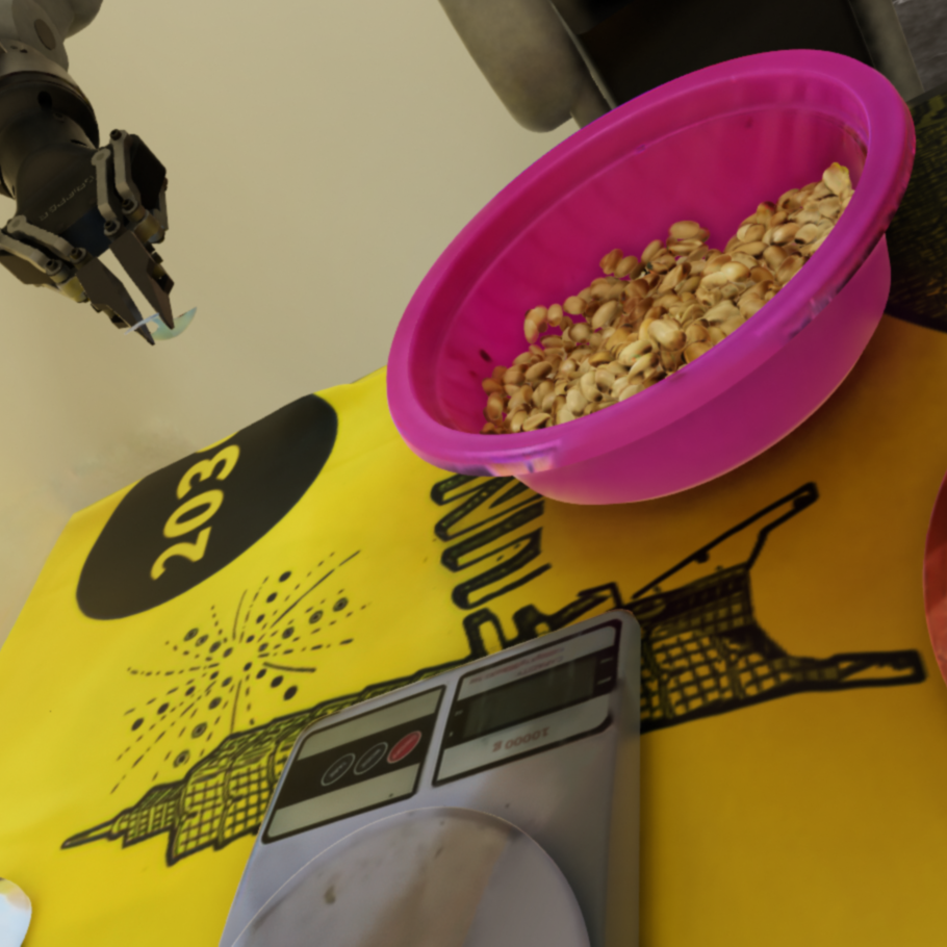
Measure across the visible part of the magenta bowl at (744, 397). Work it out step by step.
Actual span ≈ 22.3 cm
Edge pixels: (421, 457), (914, 128)
Apparent span = √((914 - 421)² + (457 - 128)²) = 593 px
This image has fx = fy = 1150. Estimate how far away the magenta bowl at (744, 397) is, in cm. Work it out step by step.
Depth = focal length · actual span / apparent span = 1150 · 22.3 / 593 = 43.2 cm
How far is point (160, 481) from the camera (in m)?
0.790
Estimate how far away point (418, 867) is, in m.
0.360
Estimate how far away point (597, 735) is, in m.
0.373
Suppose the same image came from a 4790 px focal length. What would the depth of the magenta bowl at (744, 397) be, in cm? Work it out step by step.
Depth = focal length · actual span / apparent span = 4790 · 22.3 / 593 = 180.1 cm
